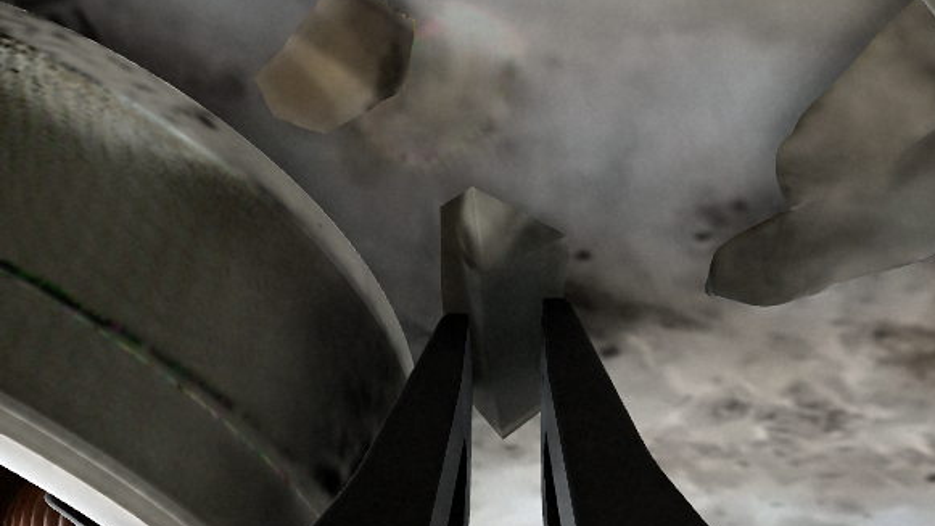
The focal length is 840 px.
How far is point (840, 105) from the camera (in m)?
0.070
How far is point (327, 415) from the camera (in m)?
0.087
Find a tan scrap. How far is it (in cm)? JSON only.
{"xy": [350, 76], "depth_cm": 8.6}
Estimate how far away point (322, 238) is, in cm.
9.3
